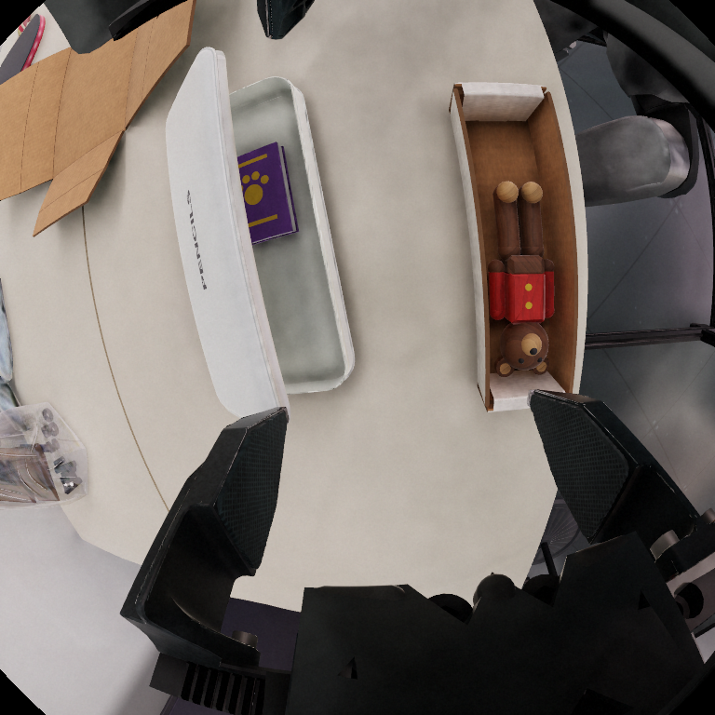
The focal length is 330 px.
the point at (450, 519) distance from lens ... 9.6 inches
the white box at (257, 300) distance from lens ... 5.0 inches
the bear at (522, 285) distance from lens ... 6.2 inches
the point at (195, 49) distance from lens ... 6.0 inches
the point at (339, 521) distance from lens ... 10.4 inches
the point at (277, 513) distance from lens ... 10.8 inches
